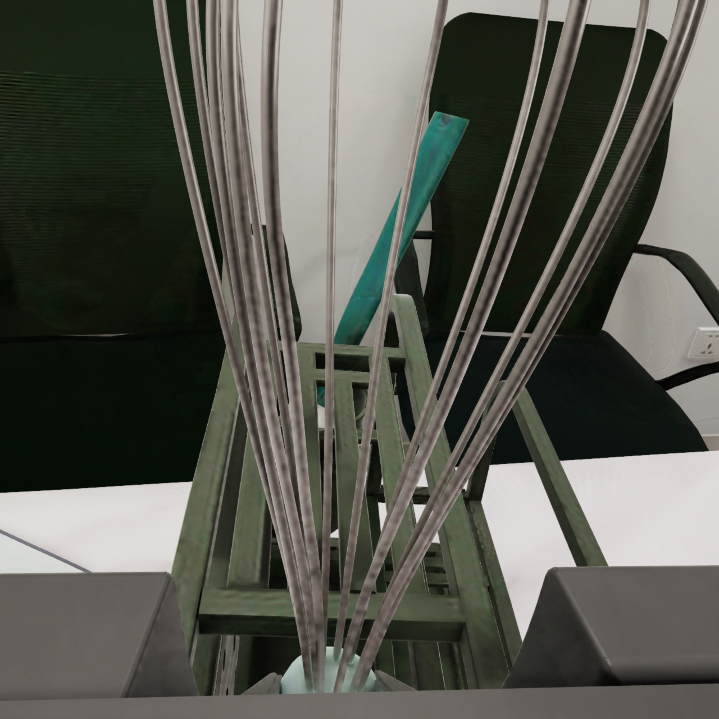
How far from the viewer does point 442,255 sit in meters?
1.25

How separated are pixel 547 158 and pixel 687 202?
1.449 ft

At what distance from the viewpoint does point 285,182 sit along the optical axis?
4.279 ft

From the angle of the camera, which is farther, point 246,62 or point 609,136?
point 246,62

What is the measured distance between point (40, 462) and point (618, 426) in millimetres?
952

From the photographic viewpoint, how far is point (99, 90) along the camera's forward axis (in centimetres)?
108.2

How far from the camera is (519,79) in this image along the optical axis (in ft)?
3.93

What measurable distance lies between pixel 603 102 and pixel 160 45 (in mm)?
1316

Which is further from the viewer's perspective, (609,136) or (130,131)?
(130,131)

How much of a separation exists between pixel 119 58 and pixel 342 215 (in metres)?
0.49

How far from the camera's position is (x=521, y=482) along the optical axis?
0.65 meters

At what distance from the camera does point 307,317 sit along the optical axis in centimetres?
146.9

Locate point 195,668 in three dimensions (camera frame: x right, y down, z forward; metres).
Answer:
(-0.061, 0.115, 0.247)

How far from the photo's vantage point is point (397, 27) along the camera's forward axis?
1186mm

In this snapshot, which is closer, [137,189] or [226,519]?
[226,519]

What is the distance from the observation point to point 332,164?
10.9 centimetres

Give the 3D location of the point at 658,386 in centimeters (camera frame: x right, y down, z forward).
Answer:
(60.0, 5.5, 133.8)
